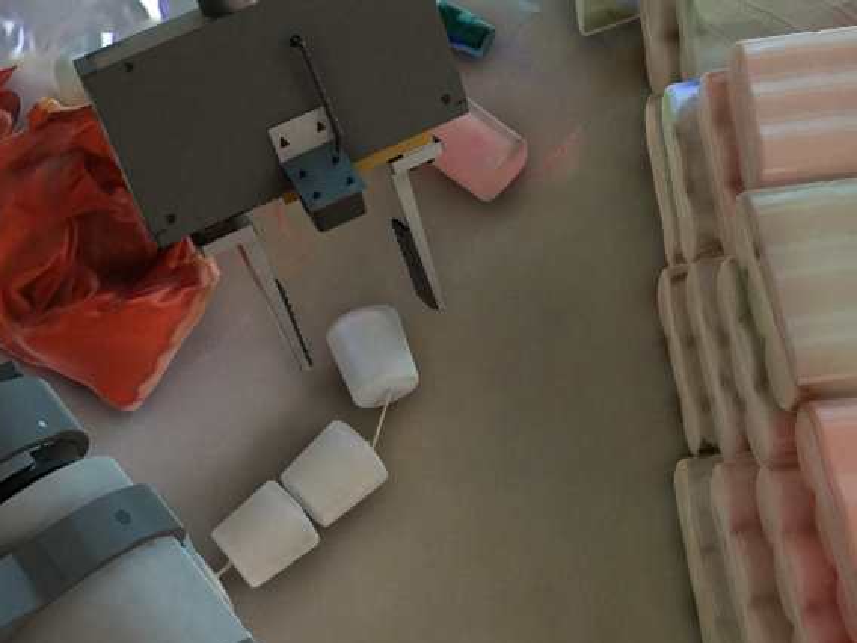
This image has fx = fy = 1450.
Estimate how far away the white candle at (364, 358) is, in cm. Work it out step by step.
True span ≈ 3.5 cm
Edge pixels: (339, 367), (407, 344)
Span in the image = sqrt((407 - 339)^2 + (367 - 344)^2) = 72 px
Depth = focal length * true span / span in the image = 1450 * 3.5 / 72 = 70.5 cm
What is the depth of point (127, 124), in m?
0.622
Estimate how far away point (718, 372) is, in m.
0.659
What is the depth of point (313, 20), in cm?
63.1
